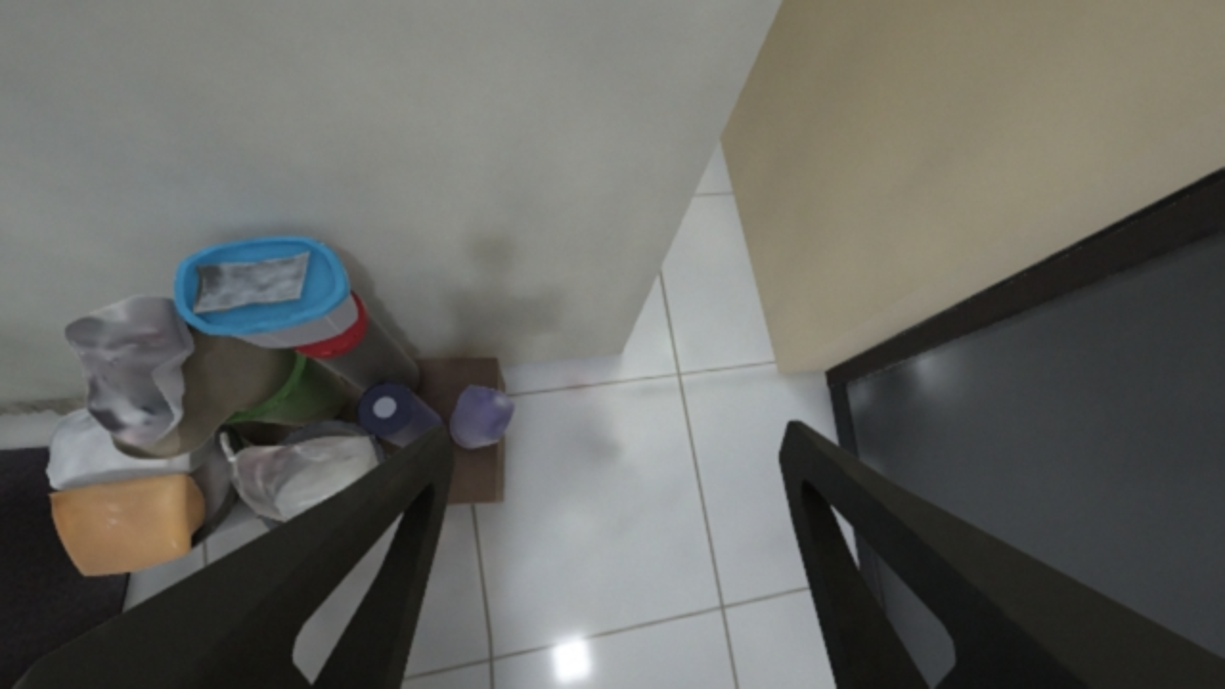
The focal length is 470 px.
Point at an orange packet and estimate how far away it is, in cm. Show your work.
Position in the image: (94, 515)
Opposite edges: (123, 480), (138, 569)
Size in pixels = √((138 − 123)² + (569 − 480)²) = 90 px
Physical size ≈ 10.4 cm
Depth = focal length × physical size ÷ size in pixels = 470 × 10.4 ÷ 90 = 54.3 cm
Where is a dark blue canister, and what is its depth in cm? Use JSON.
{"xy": [402, 410], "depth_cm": 62.5}
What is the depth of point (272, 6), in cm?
30.0
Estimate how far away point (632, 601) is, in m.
0.942
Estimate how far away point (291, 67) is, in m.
0.340
